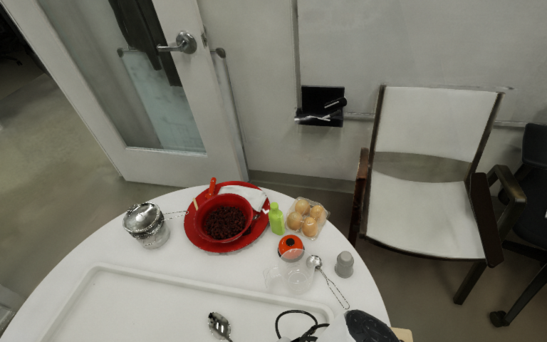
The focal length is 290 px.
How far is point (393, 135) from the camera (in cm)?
131.3
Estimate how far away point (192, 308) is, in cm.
68.2
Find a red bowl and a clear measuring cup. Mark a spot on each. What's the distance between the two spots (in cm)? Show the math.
Red bowl: pixel (214, 202), depth ≈ 84.6 cm
Clear measuring cup: pixel (294, 271), depth ≈ 72.4 cm
Difference in the image plane ≈ 27.8 cm
Depth difference = 84.6 − 72.4 = 12.2 cm
Distance = √(difference in the image plane² + depth difference²) = √(27.8² + 12.2²) = 30.4 cm
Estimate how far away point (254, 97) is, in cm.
149.9
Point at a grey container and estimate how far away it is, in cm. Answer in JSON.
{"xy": [344, 270], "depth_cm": 67.7}
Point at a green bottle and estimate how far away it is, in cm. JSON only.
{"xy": [278, 221], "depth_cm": 75.4}
